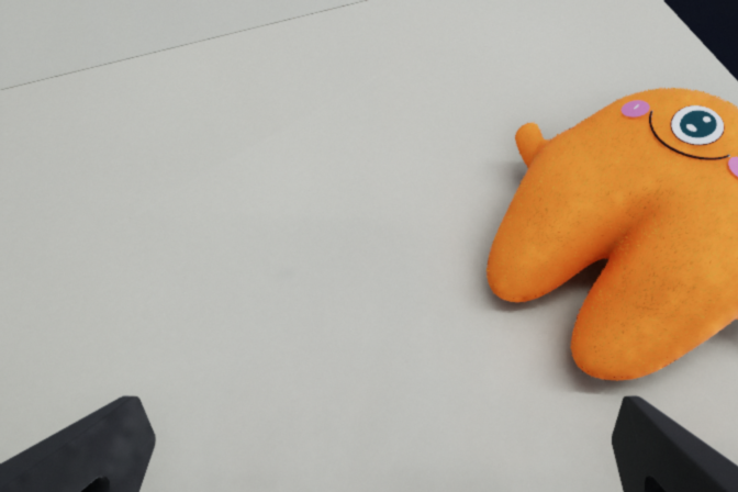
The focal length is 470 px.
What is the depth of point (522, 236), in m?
0.160
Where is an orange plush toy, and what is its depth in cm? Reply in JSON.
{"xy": [663, 174], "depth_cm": 14.8}
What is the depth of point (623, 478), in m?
0.097
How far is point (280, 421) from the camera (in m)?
0.158
